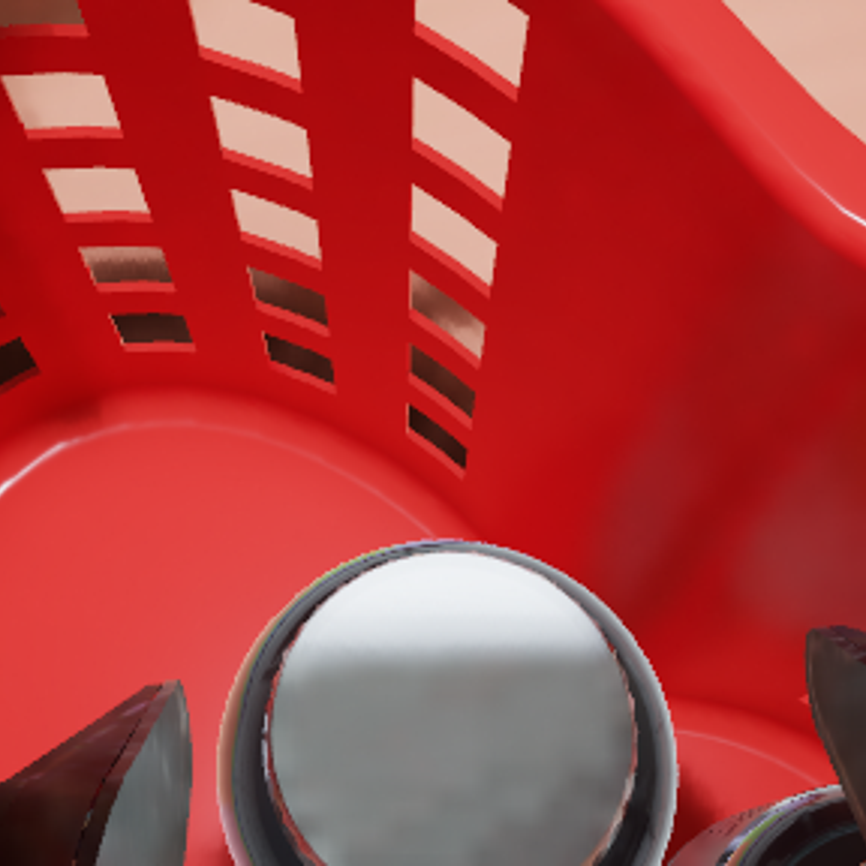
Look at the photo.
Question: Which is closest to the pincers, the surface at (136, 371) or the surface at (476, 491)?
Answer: surface at (476, 491)

